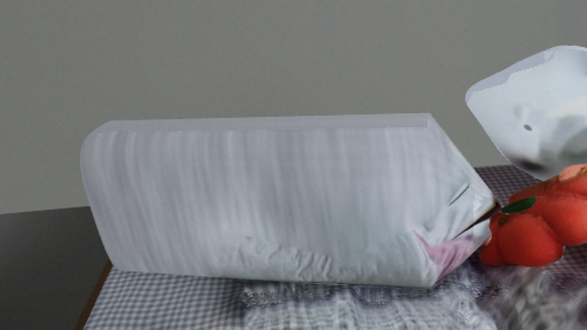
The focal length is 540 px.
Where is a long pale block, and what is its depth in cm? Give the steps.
Pixel: (218, 204)
Edge pixels: (88, 202), (499, 202)
Span in the image = 499 - 88 = 411 px
Actual span ≈ 103.4 cm
Depth = focal length * actual span / span in the image = 540 * 103.4 / 411 = 135.9 cm
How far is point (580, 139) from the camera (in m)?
1.43
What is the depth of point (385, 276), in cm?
127.3
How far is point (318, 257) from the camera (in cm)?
129.1
